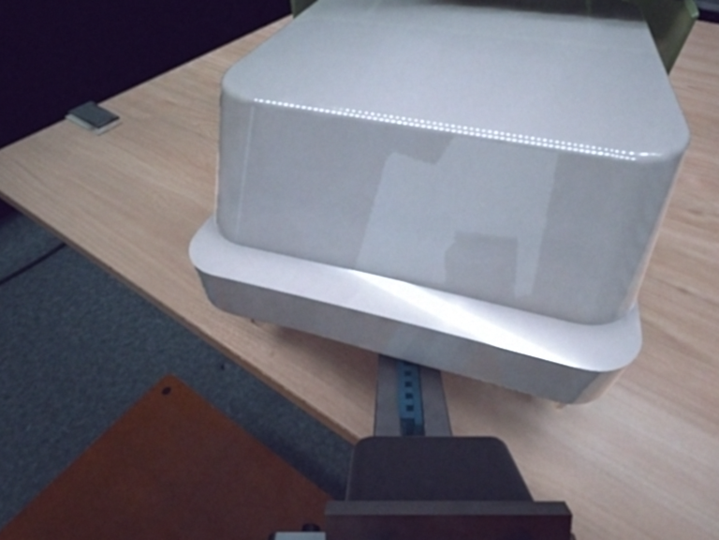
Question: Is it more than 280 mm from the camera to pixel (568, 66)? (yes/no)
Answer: no

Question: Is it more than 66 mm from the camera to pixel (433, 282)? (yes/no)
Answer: yes

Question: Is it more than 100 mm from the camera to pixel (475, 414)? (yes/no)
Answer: yes

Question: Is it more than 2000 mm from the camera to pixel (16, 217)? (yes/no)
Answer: no

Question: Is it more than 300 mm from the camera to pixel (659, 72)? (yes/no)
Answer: no

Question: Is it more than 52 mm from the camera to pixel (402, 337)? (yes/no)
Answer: yes

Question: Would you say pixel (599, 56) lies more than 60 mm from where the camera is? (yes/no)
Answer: yes

